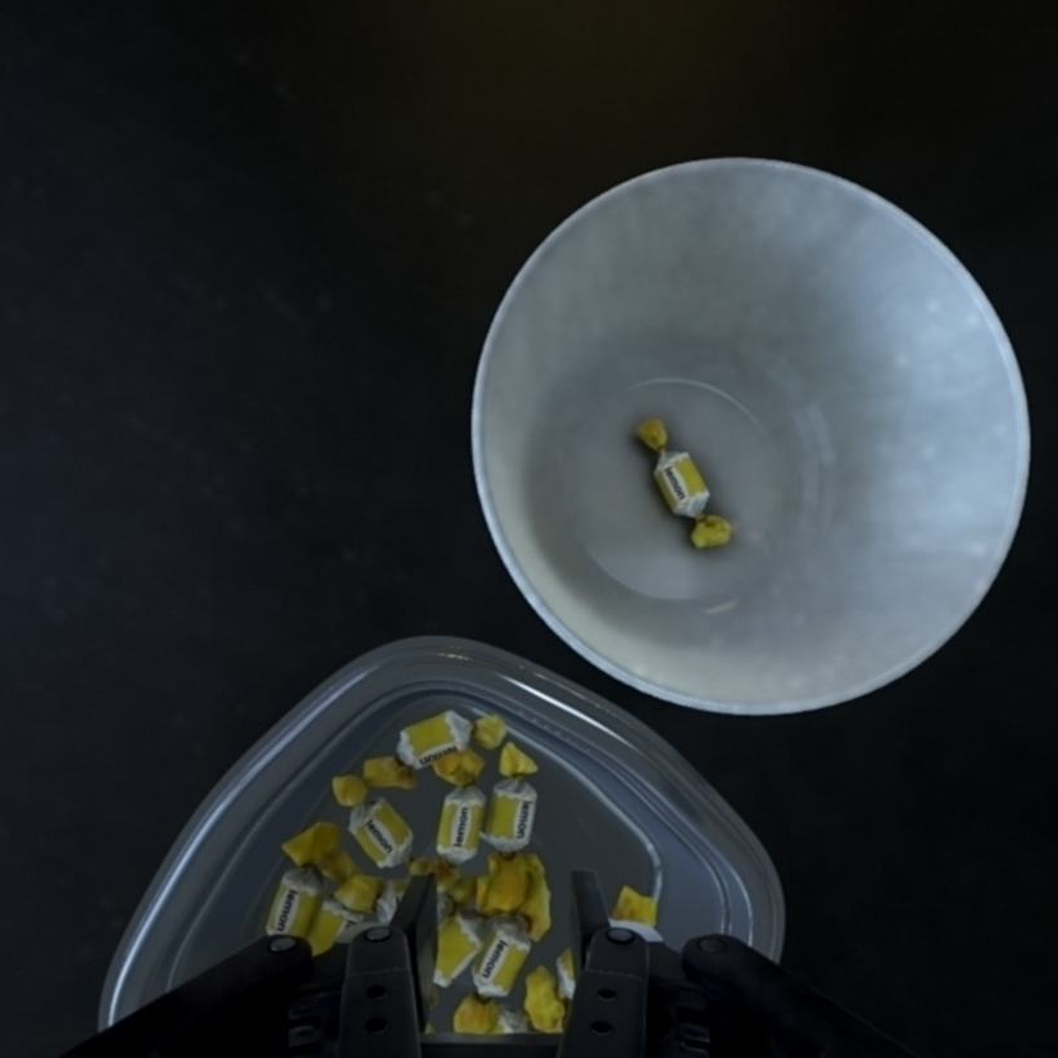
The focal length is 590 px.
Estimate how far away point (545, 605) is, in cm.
15.6
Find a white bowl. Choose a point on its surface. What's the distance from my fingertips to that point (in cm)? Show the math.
Where the fingertips would meet: at (502, 906), depth ≈ 17.1 cm
White bowl: at (747, 369), depth ≈ 23.5 cm
Ahead = object depth − fingertip depth = 23.5 − 17.1 = 6.4 cm
Right of the fingertips ≈ 9.6 cm
Down from the fingertips ≈ -18.0 cm
Straight-line distance = √(ahead² + right² + down²) = √(6.4² + 9.6² + (-18.0)²) = 21.4 cm
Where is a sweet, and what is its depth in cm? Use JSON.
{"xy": [376, 813], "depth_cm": 21.0}
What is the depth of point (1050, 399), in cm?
25.8
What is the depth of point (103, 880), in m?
0.215
